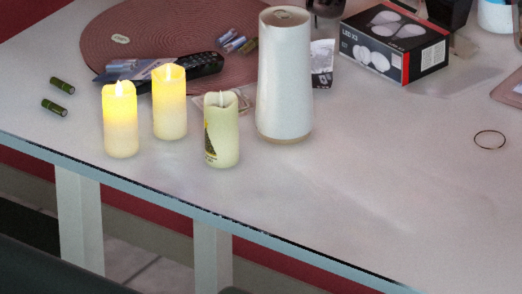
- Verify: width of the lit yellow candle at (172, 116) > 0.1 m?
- No
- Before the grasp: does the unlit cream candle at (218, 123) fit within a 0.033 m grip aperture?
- No
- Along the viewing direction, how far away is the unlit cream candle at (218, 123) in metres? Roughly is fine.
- 3.0 m
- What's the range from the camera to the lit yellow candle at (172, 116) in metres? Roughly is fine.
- 3.1 m
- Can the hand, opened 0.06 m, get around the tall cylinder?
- No
